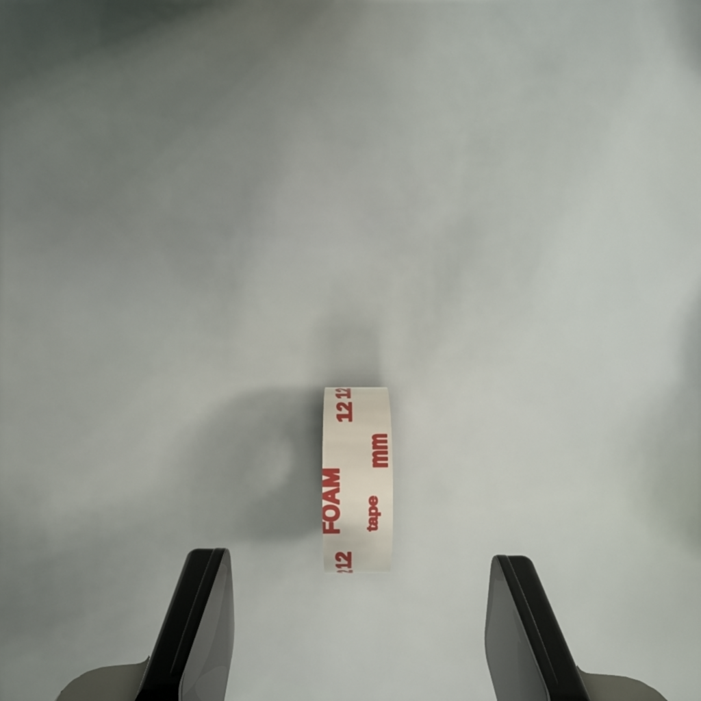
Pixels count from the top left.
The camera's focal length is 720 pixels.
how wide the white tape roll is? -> About 1.6 cm.
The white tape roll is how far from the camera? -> About 16.1 cm.
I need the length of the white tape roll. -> About 4.3 cm.
